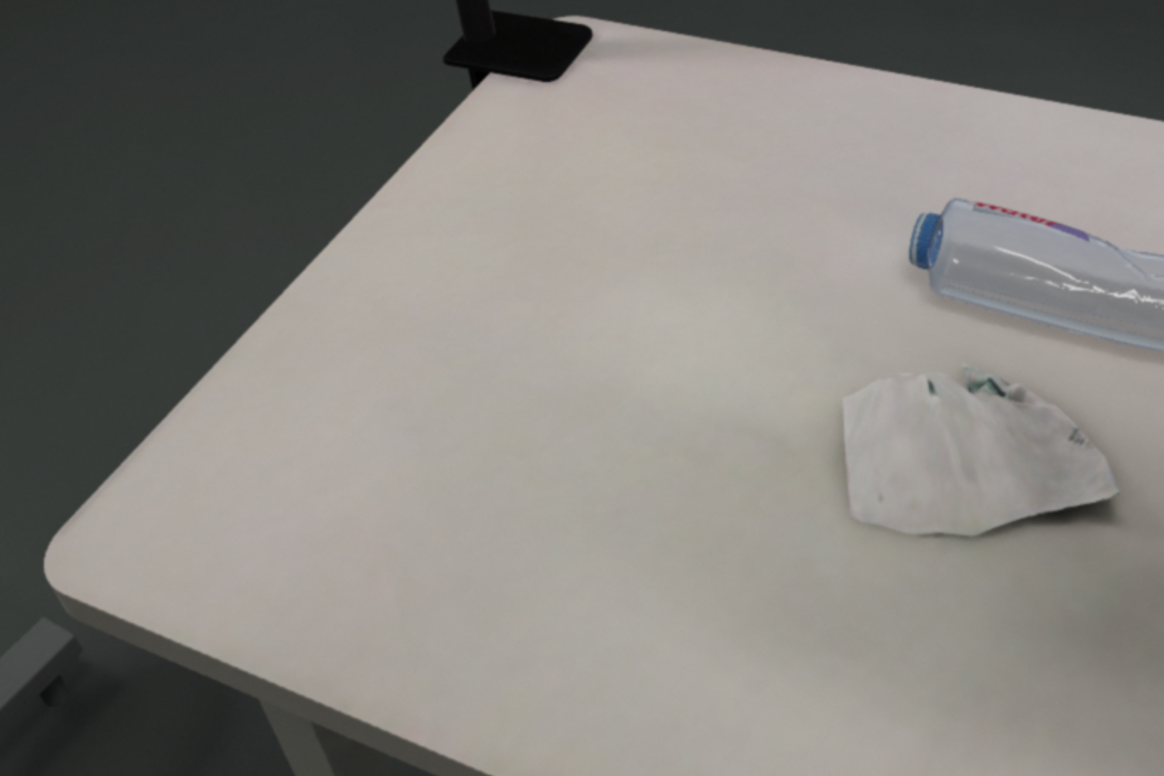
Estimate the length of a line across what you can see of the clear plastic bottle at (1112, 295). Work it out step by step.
True size ≈ 5.4 cm
Opposite edges: (1104, 339), (1122, 249)
Size in pixels = √((1122 - 1104)² + (339 - 249)²) = 92 px
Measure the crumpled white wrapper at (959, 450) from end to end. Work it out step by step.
True size ≈ 12.5 cm
Opposite edges: (846, 468), (1081, 431)
Size in pixels = √((1081 - 846)² + (468 - 431)²) = 238 px
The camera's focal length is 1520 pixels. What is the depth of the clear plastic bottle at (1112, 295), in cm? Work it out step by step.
Distance from the camera = focal length · true size / size in pixels = 1520 · 5.4 / 92 = 89.2 cm
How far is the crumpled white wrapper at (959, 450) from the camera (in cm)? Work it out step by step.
Distance from the camera = focal length · true size / size in pixels = 1520 · 12.5 / 238 = 79.8 cm
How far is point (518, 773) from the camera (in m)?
0.701
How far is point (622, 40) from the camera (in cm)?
116.6
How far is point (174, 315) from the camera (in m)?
2.138
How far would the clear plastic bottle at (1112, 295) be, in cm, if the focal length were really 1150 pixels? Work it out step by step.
Distance from the camera = focal length · true size / size in pixels = 1150 · 5.4 / 92 = 67.5 cm
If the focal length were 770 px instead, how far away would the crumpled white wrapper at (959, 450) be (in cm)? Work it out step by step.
Distance from the camera = focal length · true size / size in pixels = 770 · 12.5 / 238 = 40.4 cm
